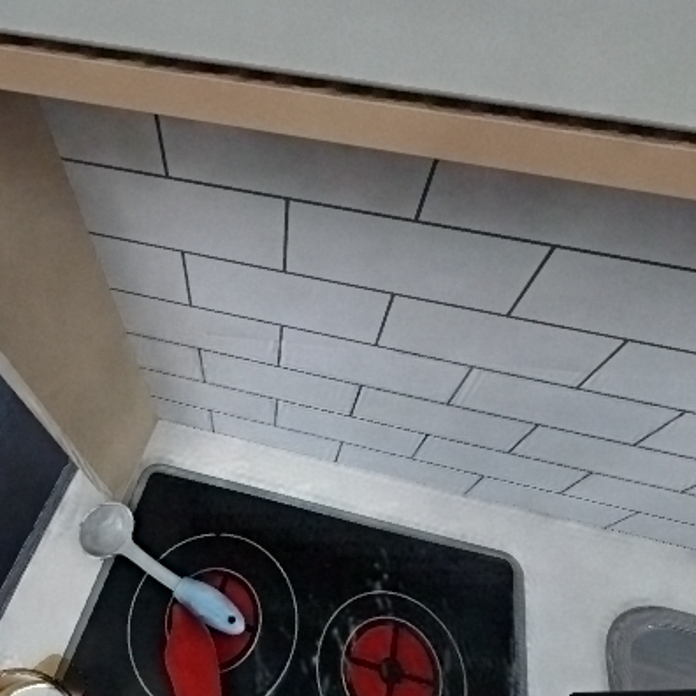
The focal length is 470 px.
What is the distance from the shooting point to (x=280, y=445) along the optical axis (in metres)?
0.356

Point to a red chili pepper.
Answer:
(197, 681)

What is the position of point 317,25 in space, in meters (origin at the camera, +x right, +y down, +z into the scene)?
(-0.007, -0.054, 0.086)

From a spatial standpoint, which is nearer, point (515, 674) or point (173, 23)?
point (173, 23)

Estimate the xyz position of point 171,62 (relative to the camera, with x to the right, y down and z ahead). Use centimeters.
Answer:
(-3.7, -5.7, 9.6)

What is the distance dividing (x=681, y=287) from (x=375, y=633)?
244 millimetres

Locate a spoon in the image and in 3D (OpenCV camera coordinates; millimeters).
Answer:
(116, 528), at (-162, 126, 294)

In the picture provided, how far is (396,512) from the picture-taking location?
0.346 meters

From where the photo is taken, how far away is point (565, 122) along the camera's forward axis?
0.321 feet

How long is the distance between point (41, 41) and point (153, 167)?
0.089 meters

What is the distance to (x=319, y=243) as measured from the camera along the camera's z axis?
0.663 ft

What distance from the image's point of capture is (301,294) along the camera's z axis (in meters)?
0.226

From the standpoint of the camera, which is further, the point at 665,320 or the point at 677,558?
the point at 677,558

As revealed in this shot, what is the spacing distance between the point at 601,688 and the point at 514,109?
0.346m

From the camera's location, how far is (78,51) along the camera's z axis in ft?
0.311

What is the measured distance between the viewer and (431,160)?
0.559ft

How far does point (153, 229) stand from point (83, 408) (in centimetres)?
10.8

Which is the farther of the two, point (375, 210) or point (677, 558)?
point (677, 558)

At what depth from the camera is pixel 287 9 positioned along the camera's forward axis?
0.278ft
